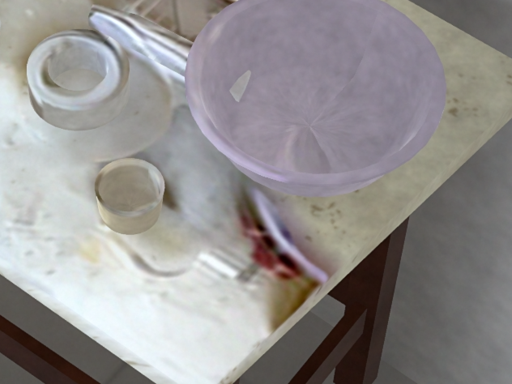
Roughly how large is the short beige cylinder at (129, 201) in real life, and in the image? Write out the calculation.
Real size ≈ 8.6 cm
Endpoints: (129, 158), (129, 234)
Size in the image = 234 − 158 = 76 px
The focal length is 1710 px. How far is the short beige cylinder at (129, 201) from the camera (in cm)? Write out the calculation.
Depth = focal length × real size / size in the image = 1710 × 8.6 / 76 = 193.5 cm
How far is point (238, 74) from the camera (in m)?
2.03
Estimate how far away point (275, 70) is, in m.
2.05
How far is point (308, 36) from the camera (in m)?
2.04
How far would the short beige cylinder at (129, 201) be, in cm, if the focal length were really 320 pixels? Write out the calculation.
Depth = focal length × real size / size in the image = 320 × 8.6 / 76 = 36.2 cm
